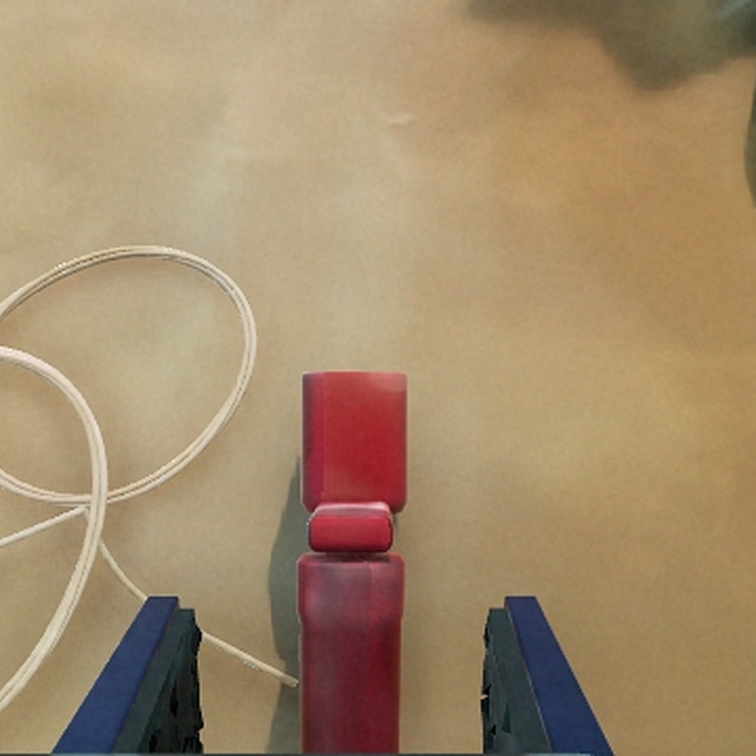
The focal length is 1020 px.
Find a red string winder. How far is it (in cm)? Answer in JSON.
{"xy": [349, 681], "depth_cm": 13.6}
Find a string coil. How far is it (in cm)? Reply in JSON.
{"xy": [173, 471], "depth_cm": 19.0}
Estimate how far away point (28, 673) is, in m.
0.169
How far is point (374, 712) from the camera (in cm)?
13.7
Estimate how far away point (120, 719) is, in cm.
9.4
